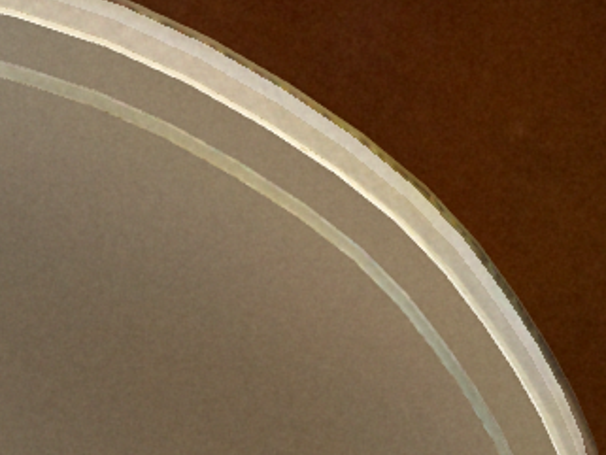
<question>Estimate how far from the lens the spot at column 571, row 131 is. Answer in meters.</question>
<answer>Approx. 0.094 m</answer>
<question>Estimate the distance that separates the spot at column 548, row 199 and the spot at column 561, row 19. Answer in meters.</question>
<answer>Approx. 0.018 m</answer>
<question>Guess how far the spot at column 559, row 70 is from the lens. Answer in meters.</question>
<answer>Approx. 0.092 m</answer>
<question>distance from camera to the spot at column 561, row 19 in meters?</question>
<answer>Approx. 0.091 m</answer>
